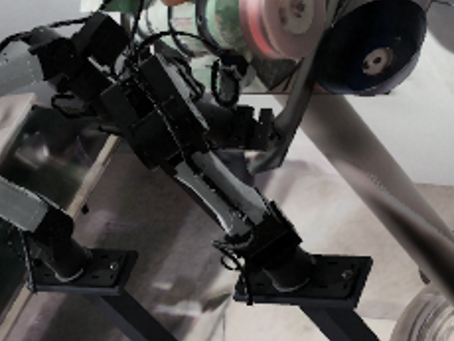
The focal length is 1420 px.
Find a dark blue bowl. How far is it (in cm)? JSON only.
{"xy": [374, 34], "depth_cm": 225.4}
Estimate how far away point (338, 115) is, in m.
2.492
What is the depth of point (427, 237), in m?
2.749
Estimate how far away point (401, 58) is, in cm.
219.3
